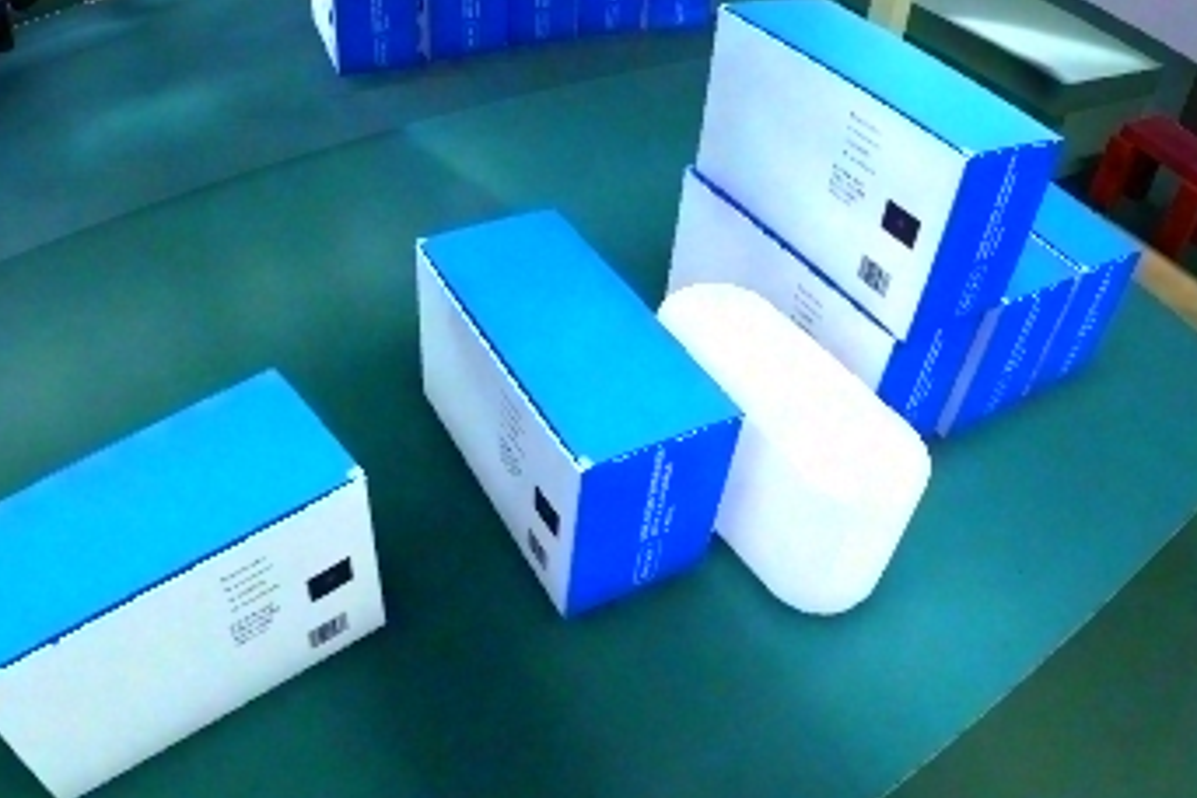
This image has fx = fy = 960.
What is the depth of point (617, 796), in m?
0.405
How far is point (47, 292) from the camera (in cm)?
63.8
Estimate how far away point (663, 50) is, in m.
0.921
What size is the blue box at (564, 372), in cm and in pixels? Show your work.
Physical size ≈ 20.9 cm
Endpoints: (473, 224), (685, 568)
Size in the image = √((685 − 473)² + (568 − 224)²) = 404 px
